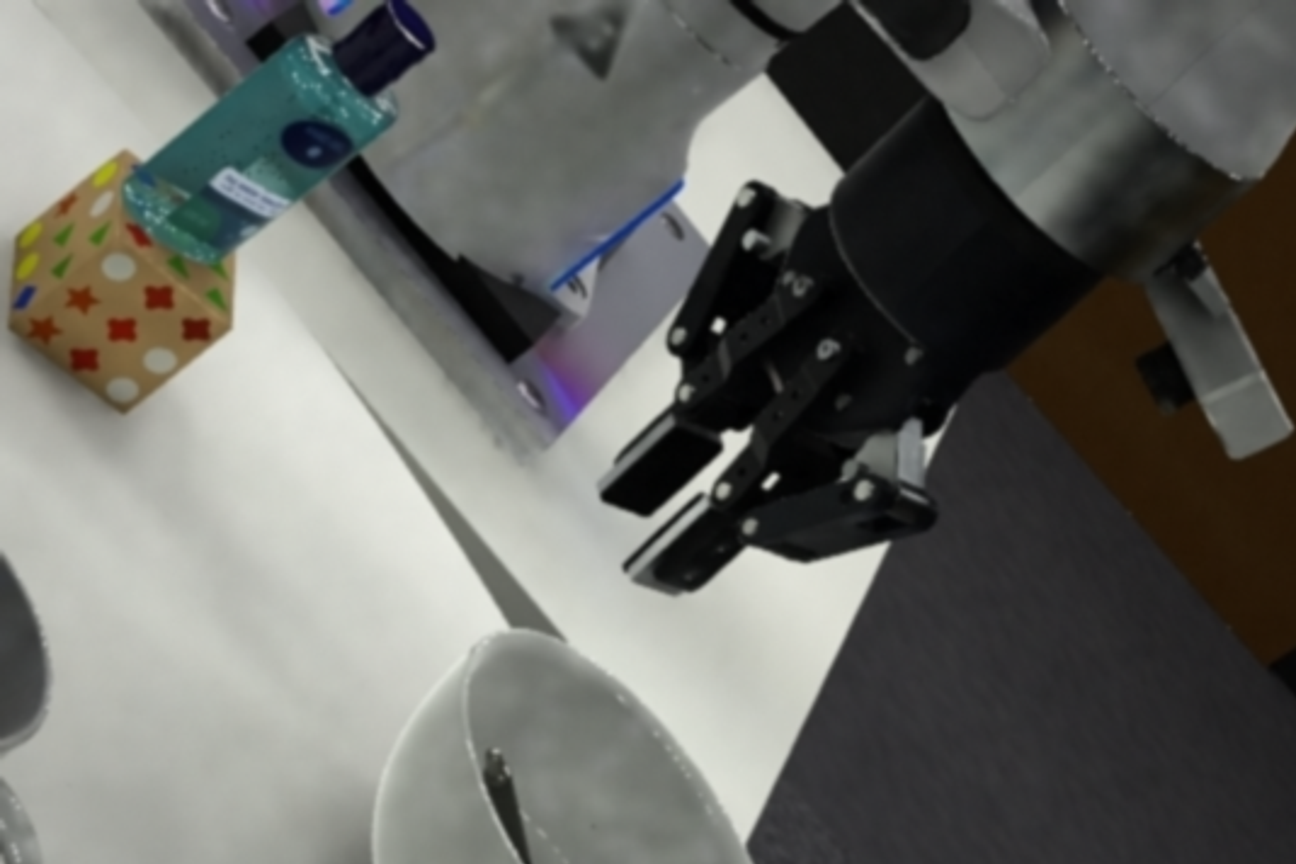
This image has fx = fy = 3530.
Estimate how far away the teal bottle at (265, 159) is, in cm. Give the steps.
Actual size: about 4.4 cm
Edge pixels: (218, 102), (298, 198)
Apparent size = sqrt((298 - 218)^2 + (198 - 102)^2) = 125 px
Depth = focal length * actual size / apparent size = 3530 * 4.4 / 125 = 124.3 cm
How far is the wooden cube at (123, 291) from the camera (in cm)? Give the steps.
Actual size: about 7.6 cm
Edge pixels: (43, 213), (193, 360)
Apparent size = sqrt((193 - 43)^2 + (360 - 213)^2) = 210 px
Depth = focal length * actual size / apparent size = 3530 * 7.6 / 210 = 127.8 cm
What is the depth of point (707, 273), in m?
1.08
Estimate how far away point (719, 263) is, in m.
1.08
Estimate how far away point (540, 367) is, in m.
1.50
